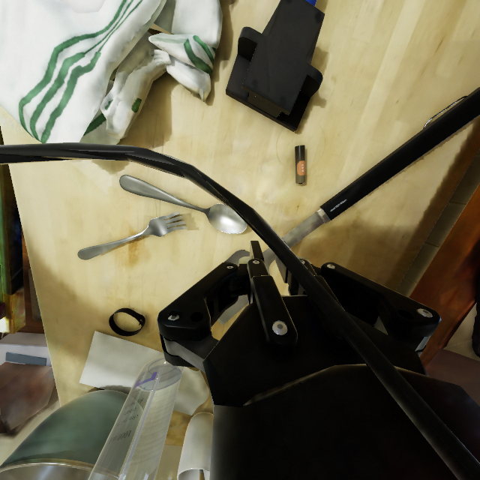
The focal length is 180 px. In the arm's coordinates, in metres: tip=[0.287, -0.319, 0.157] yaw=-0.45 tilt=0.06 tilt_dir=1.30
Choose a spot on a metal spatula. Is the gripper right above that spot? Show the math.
Metal spatula: at (471, 107)
Spot straight below the gripper: (253, 217)
Error right in the image ≈ 0.253 m
Error up in the image ≈ 0.145 m
Image right, in the arm's axes = (cos(yaw), sin(yaw)) = (cos(-0.45), sin(-0.45)) = (0.900, -0.435)
Image up, in the arm's axes = (-sin(yaw), cos(yaw)) = (0.435, 0.900)
Move = error right × image right + error up × image up = 0.253 × (0.900, -0.435) + 0.145 × (0.435, 0.900) = (0.291, 0.020) m
Target = tip + move = (0.287, -0.319) + (0.291, 0.020) = (0.578, -0.299) m
Length of the move = √(0.291² + 0.020²) = 0.292 m
Lined up (within 0.02 m)? 0.292 ≥ 0.02, so no
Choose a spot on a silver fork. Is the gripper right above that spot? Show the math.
Silver fork: at (152, 229)
Spot straight below the gripper: (253, 217)
Error right in the image ≈ -0.158 m
Error up in the image ≈ -0.020 m
Image right, in the arm's axes = (cos(yaw), sin(yaw)) = (cos(-0.45), sin(-0.45)) = (0.900, -0.435)
Image up, in the arm's axes = (-sin(yaw), cos(yaw)) = (0.435, 0.900)
Move = error right × image right + error up × image up = -0.158 × (0.900, -0.435) + (-0.020) × (0.435, 0.900) = (-0.151, 0.051) m
Target = tip + move = (0.287, -0.319) + (-0.151, 0.051) = (0.136, -0.268) m
Length of the move = √((-0.151)² + 0.051²) = 0.159 m
Lined up (within 0.02 m)? 0.159 ≥ 0.02, so no
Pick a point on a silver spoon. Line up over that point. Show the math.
Silver spoon: at (231, 220)
Spot straight below the gripper: (253, 217)
Error right in the image ≈ -0.035 m
Error up in the image ≈ -0.005 m
Image right, in the arm's axes = (cos(yaw), sin(yaw)) = (cos(-0.45), sin(-0.45)) = (0.900, -0.435)
Image up, in the arm's axes = (-sin(yaw), cos(yaw)) = (0.435, 0.900)
Move = error right × image right + error up × image up = -0.035 × (0.900, -0.435) + (-0.005) × (0.435, 0.900) = (-0.034, 0.011) m
Target = tip + move = (0.287, -0.319) + (-0.034, 0.011) = (0.253, -0.308) m
Length of the move = √((-0.034)² + 0.011²) = 0.036 m
Lined up already (within 0.02 m)? 0.036 ≥ 0.02, so no
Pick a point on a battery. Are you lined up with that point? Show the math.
Battery: at (298, 173)
Spot straight below the gripper: (253, 217)
Error right in the image ≈ 0.059 m
Error up in the image ≈ 0.066 m
Image right, in the arm's axes = (cos(yaw), sin(yaw)) = (cos(-0.45), sin(-0.45)) = (0.900, -0.435)
Image up, in the arm's axes = (-sin(yaw), cos(yaw)) = (0.435, 0.900)
Move = error right × image right + error up × image up = 0.059 × (0.900, -0.435) + 0.066 × (0.435, 0.900) = (0.082, 0.034) m
Target = tip + move = (0.287, -0.319) + (0.082, 0.034) = (0.369, -0.285) m
Length of the move = √(0.082² + 0.034²) = 0.089 m
Lined up (within 0.02 m)? 0.089 ≥ 0.02, so no
